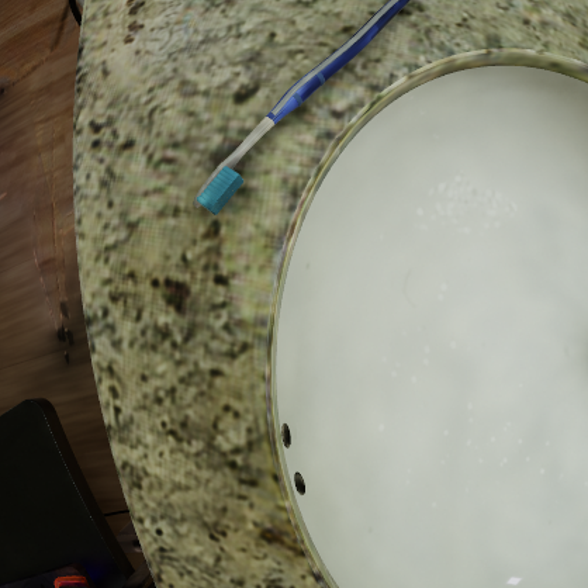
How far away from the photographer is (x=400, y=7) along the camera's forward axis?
0.22 metres

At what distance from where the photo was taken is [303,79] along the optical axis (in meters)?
0.21

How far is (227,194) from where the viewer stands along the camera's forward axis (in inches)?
8.32

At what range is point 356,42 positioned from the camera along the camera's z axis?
0.21m

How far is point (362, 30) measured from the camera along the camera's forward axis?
211 millimetres

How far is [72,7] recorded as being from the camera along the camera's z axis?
0.29 m

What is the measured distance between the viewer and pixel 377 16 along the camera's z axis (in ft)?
0.69

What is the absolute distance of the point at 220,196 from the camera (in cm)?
20.8
